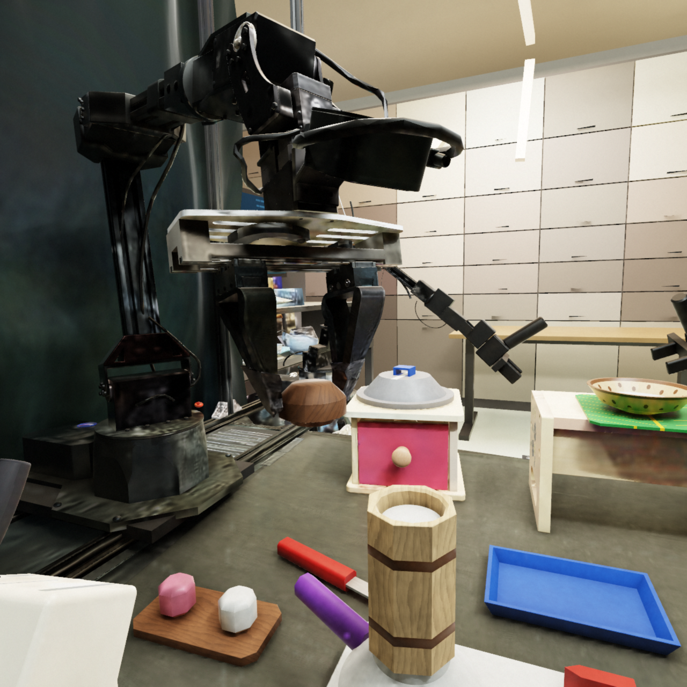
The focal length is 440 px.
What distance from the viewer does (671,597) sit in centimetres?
37.1

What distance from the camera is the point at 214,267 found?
26.5cm

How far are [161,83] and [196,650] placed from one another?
1.492 ft

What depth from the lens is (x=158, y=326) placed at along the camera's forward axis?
21.27 inches

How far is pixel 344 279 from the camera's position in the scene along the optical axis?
0.966ft

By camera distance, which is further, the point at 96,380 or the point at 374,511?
the point at 96,380

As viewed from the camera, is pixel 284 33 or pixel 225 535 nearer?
pixel 284 33

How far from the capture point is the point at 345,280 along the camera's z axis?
291mm

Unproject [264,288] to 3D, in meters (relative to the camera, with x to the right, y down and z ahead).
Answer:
(-0.044, -0.031, 0.246)

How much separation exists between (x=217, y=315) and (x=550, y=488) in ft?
2.11

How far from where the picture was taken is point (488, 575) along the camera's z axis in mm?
381

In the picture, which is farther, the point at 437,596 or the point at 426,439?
the point at 426,439

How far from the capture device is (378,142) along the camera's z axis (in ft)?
0.61

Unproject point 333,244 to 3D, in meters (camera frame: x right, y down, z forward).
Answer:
(-0.007, -0.069, 0.307)

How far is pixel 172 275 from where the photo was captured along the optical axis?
2.486 ft

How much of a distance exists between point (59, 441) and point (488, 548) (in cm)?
52.2

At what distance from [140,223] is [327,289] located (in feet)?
1.16
